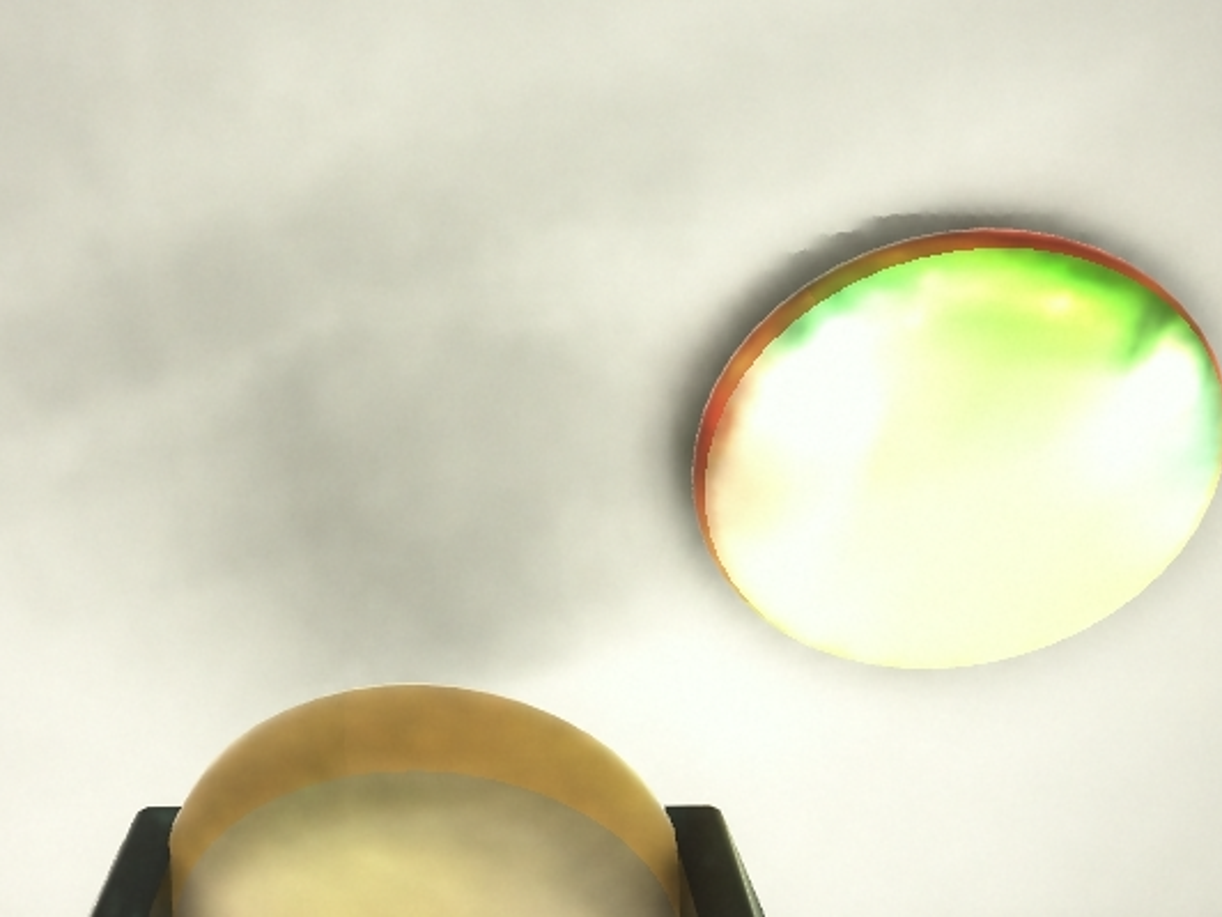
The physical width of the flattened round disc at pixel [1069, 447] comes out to seven centimetres.
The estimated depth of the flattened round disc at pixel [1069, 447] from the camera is sixteen centimetres.
